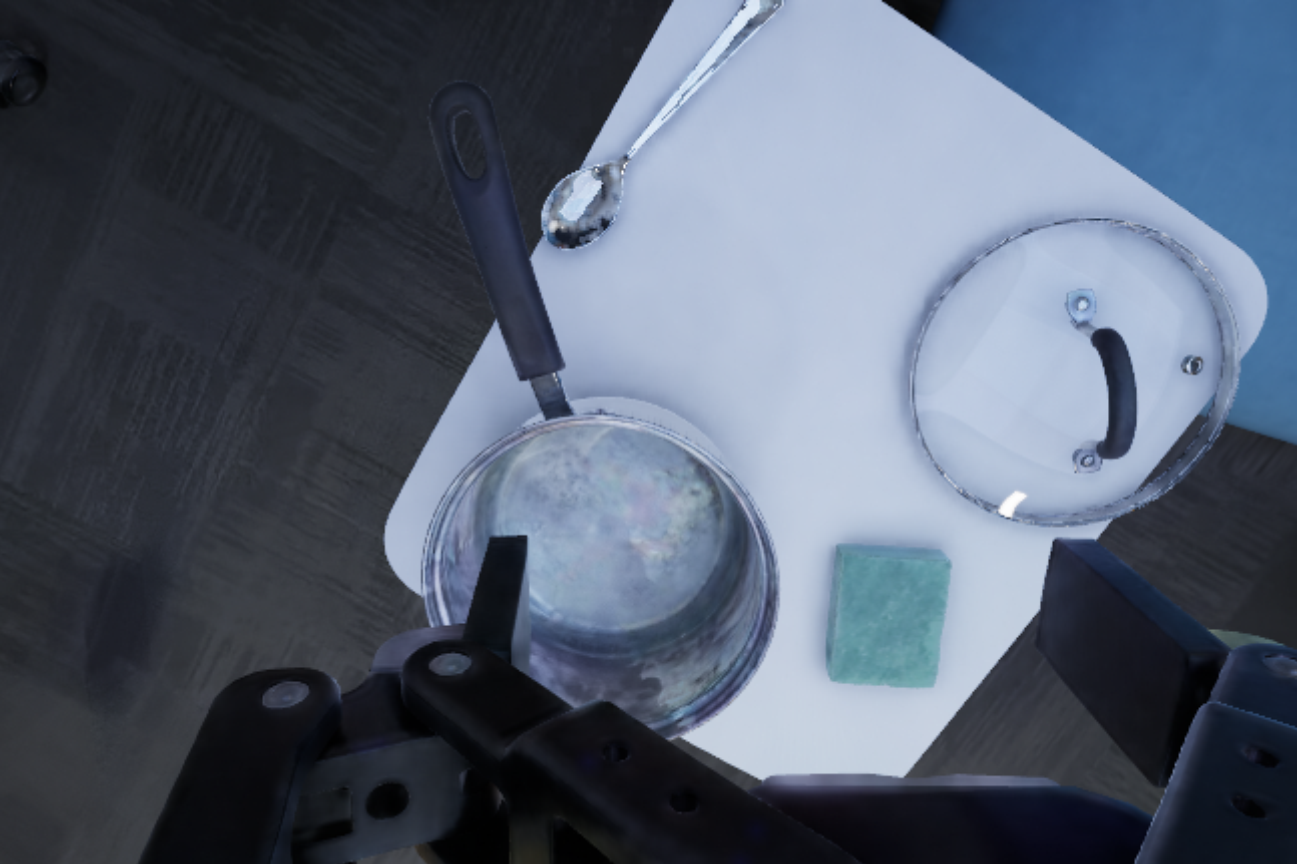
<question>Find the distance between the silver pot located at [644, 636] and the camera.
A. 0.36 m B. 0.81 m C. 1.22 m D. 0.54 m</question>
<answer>D. 0.54 m</answer>
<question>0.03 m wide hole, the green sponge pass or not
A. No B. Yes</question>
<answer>A. No</answer>
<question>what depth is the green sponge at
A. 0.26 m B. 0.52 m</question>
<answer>B. 0.52 m</answer>
